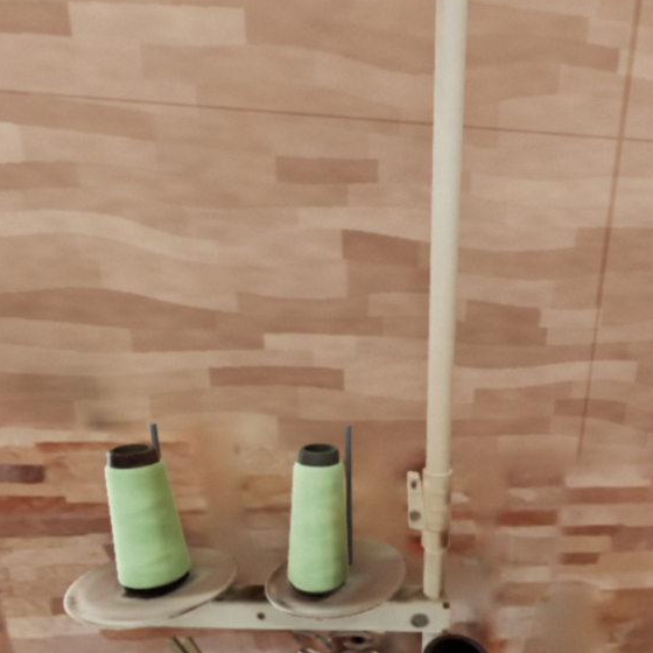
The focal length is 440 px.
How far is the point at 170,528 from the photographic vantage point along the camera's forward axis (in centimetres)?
34.2

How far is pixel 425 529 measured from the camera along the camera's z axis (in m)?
0.297

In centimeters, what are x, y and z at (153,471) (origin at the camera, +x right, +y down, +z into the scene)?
(-12.2, 12.4, 34.0)

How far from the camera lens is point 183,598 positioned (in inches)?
12.64

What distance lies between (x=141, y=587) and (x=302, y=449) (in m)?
0.164

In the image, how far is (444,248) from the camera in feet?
0.992

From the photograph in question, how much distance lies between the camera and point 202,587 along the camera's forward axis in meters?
0.336

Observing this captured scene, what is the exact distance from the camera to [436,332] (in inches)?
11.91

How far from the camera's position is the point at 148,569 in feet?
1.075

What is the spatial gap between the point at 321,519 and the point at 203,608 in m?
0.124

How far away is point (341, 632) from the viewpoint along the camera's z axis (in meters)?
0.304

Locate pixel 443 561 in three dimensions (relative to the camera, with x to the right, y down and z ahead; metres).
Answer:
(0.093, 0.197, 0.296)

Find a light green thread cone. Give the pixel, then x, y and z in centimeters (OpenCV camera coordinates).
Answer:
(145,542), at (-13.2, 17.7, 32.9)
